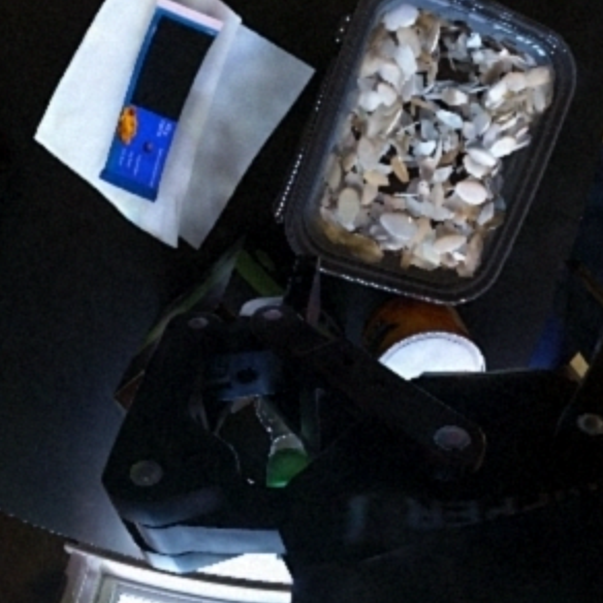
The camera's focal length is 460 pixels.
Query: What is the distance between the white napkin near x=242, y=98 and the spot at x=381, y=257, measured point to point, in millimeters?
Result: Approximately 143 mm.
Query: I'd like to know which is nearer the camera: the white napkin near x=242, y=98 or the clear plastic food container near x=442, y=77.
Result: The clear plastic food container.
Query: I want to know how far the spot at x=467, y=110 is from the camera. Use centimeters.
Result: Approximately 24.9 cm.
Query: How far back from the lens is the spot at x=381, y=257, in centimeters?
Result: Approximately 29.1 cm.
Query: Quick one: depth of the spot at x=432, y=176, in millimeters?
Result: Approximately 267 mm.
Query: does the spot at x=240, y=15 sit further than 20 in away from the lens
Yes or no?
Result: No.
